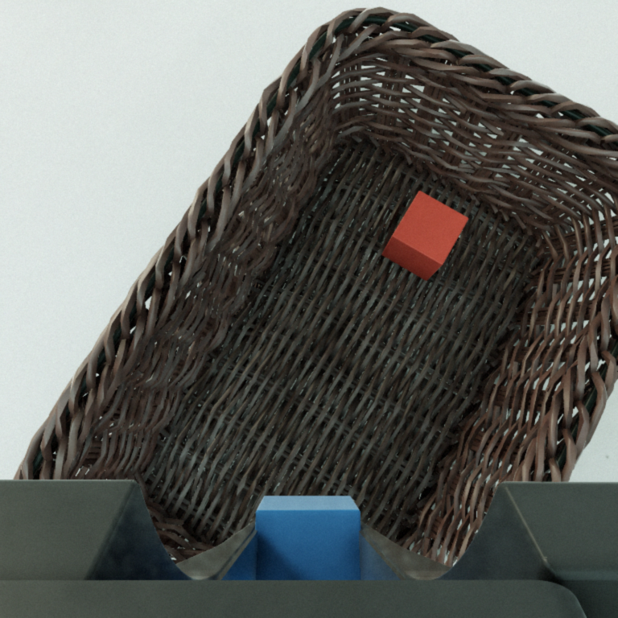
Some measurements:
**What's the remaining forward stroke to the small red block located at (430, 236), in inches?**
5 inches.

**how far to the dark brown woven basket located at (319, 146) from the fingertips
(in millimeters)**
200 millimeters.

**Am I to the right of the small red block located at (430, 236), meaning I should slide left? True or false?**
False.

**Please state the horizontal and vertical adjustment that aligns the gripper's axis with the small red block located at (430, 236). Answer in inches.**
2 inches right / 2 inches up.

